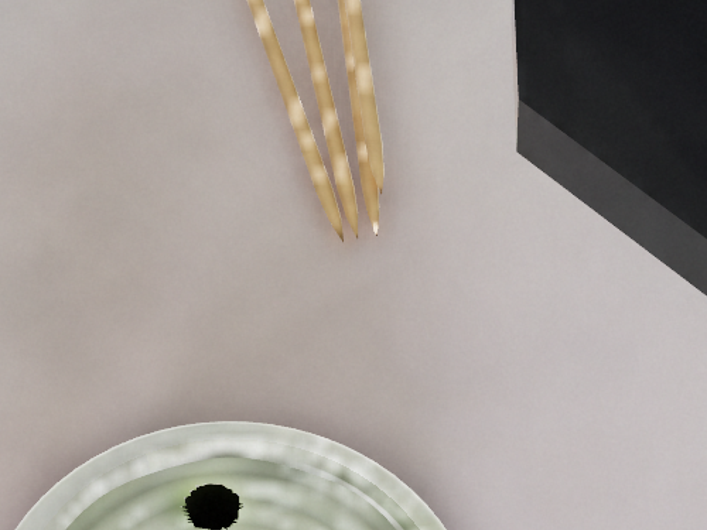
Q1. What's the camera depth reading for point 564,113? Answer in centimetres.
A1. 12.5

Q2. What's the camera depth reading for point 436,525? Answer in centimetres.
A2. 20.1

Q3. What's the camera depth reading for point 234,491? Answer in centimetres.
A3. 20.5

